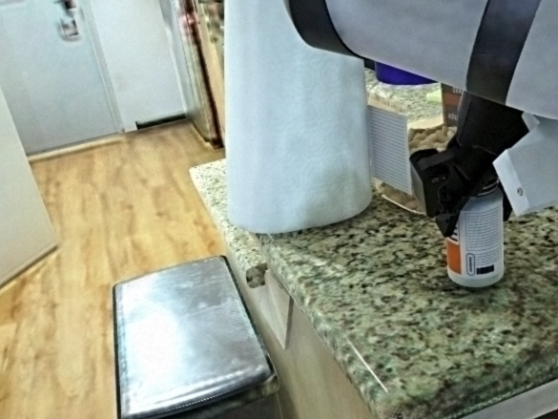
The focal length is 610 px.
**Depth to the trash bin at (198, 398), please.**
941mm.

**Is the distance from the camera to the point at (275, 203) greater than the distance to the point at (463, 301)? Reply YES or NO.**
YES.

**Say which is more distant from the camera: the point at (385, 25) or the point at (266, 111).**
The point at (266, 111).

**the depth at the white paper towel roll at (309, 103)?**
645mm.

